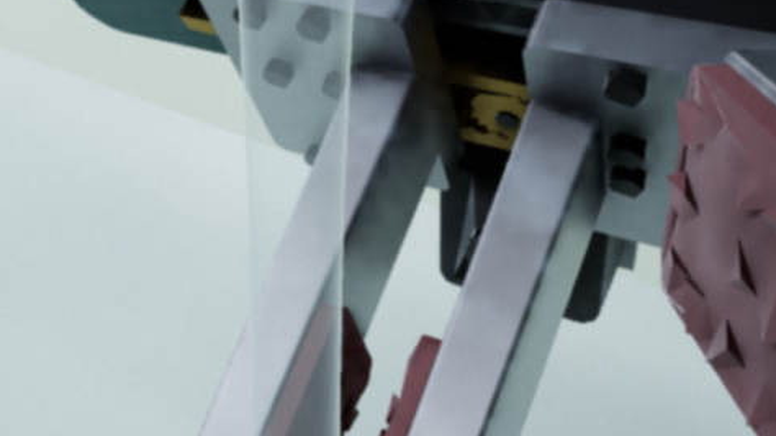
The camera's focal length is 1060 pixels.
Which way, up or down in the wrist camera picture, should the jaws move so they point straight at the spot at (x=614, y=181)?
down
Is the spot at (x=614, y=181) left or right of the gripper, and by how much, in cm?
3.5 to the right
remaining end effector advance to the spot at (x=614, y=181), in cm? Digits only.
3.9
